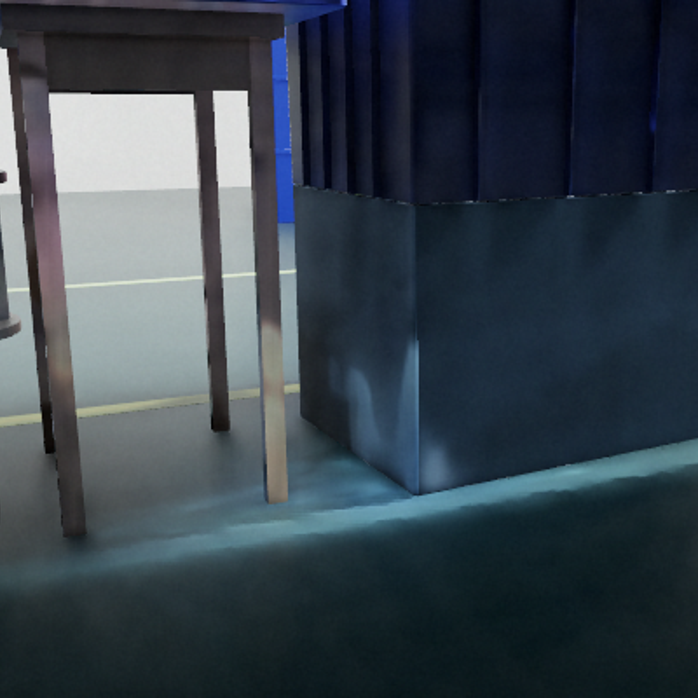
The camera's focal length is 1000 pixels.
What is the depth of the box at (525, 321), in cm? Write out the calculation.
True span ≈ 35.0 cm
Opposite edges: (525, 474), (526, 199)
Span in the image = √((526 - 525)² + (474 - 199)²) = 275 px
Depth = focal length × true span / span in the image = 1000 × 35.0 / 275 = 127.3 cm
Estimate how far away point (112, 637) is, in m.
0.89
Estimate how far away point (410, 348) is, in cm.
117.7
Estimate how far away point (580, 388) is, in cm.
130.3
